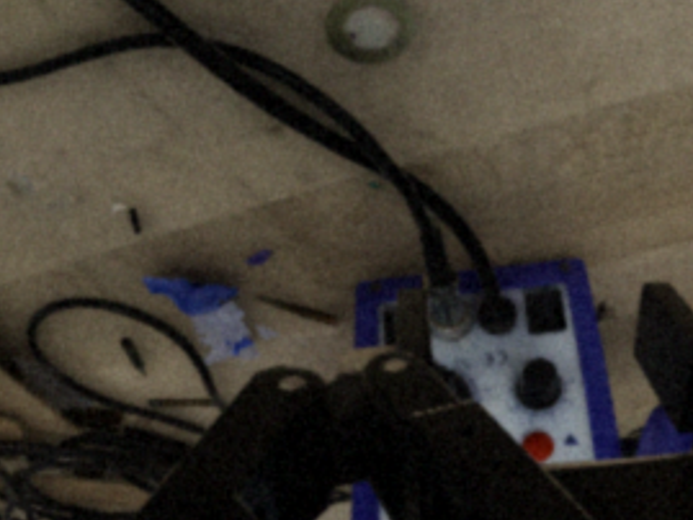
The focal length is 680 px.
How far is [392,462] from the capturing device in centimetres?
12.3

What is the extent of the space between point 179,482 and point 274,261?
8.13 inches

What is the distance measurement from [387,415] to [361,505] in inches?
5.62

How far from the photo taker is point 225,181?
0.839 ft

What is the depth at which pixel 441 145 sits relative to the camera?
0.777 feet

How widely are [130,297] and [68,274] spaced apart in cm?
3.3

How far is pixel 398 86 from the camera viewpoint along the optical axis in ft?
0.71

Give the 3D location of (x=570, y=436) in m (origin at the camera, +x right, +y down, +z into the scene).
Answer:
(0.082, 0.066, 0.238)

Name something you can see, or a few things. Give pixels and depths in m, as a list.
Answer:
- black cable (153,323): 0.336 m

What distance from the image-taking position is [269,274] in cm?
30.5

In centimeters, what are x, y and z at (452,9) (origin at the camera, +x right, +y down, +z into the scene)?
(3.1, -7.4, 19.1)

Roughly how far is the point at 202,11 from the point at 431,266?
0.12m

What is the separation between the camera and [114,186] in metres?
0.26

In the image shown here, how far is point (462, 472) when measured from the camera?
8.6 centimetres

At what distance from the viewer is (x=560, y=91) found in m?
0.21
